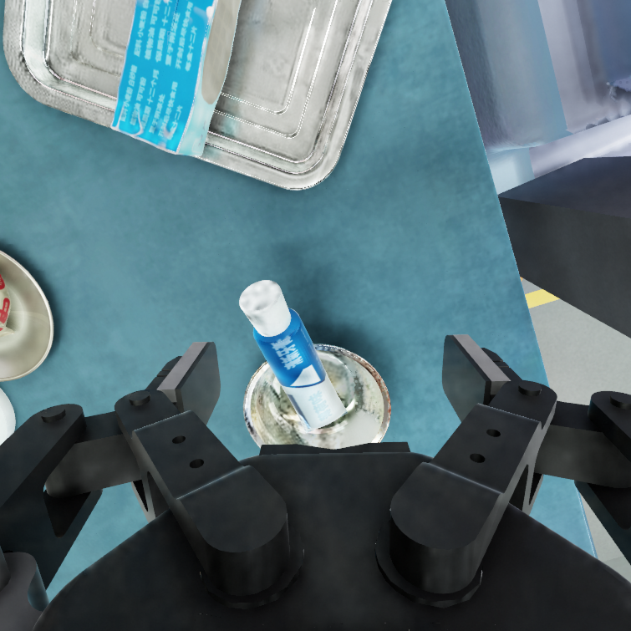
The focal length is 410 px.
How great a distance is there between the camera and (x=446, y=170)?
0.33 meters

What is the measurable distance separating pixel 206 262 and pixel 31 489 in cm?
29.6

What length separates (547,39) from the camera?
446 mm

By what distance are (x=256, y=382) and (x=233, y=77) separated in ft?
0.79

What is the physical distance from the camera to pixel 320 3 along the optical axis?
0.962ft

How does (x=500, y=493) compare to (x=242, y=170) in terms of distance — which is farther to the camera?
(x=242, y=170)

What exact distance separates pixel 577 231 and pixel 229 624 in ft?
1.72

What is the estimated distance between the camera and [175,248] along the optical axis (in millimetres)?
357

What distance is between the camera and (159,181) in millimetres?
338

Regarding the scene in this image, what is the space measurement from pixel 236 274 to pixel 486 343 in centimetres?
23.6

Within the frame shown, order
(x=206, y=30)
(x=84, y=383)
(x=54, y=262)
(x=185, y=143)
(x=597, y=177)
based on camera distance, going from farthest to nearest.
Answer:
(x=597, y=177) → (x=84, y=383) → (x=54, y=262) → (x=185, y=143) → (x=206, y=30)

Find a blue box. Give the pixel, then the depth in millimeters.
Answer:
[162, 30], 244 millimeters

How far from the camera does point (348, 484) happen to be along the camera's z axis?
0.244 ft

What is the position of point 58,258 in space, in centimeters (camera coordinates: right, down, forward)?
(-22.7, -5.0, 36.2)

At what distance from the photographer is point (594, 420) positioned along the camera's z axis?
95 mm

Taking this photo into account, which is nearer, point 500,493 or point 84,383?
point 500,493

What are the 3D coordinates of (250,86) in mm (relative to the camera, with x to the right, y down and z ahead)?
(-49, -173, 311)

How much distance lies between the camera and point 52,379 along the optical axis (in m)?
0.40
